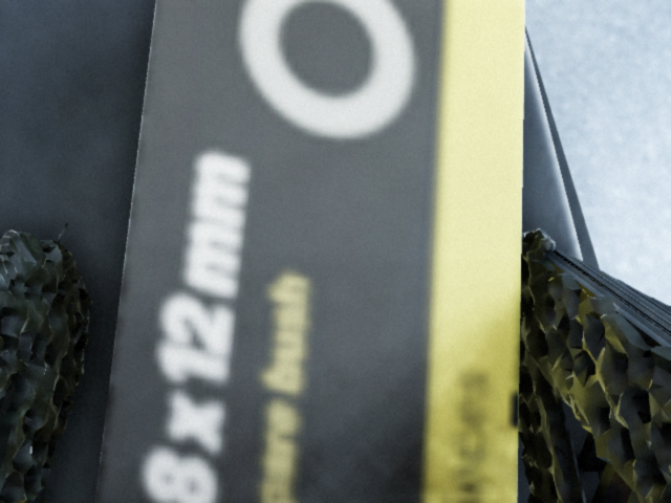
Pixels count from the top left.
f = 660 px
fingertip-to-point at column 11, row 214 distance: 5 centimetres
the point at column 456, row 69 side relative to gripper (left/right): Right
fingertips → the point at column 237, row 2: 4 centimetres
